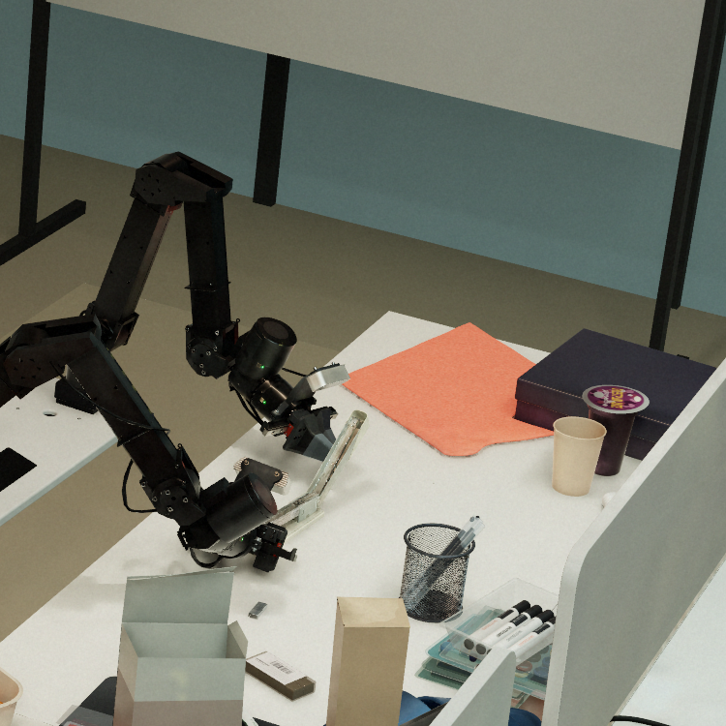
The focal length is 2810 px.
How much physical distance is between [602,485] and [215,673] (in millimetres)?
1065

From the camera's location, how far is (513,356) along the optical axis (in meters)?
4.368

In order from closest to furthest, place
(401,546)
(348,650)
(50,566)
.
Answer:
(348,650)
(401,546)
(50,566)

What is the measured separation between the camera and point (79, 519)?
5.346 metres

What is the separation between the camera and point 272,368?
3.886 meters

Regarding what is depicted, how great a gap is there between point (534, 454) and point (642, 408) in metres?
0.188

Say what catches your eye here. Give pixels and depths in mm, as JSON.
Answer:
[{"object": "beige paper cup", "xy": [582, 442], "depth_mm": 3908}, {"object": "beige stapler", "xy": [297, 510], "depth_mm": 3756}, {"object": "coral towel", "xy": [418, 386], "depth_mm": 4225}, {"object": "black mesh pen holder", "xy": [426, 612], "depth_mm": 3567}, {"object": "brown cardboard box", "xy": [375, 642], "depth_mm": 2954}]

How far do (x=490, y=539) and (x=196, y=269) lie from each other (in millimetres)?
553

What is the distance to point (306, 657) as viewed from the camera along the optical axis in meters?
3.457

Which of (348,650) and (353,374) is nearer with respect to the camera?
(348,650)

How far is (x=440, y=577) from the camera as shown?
3634 millimetres

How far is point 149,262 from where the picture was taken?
12.974 feet

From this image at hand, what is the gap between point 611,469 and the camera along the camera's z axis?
13.171ft

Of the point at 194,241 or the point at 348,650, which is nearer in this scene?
the point at 348,650

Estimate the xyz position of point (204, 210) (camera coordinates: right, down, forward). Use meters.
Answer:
(-0.217, -0.209, 3.852)

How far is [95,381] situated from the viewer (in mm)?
3438

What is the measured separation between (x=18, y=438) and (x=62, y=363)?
553 mm

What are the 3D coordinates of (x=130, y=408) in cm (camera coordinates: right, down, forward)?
(-28.6, 5.5, 345.1)
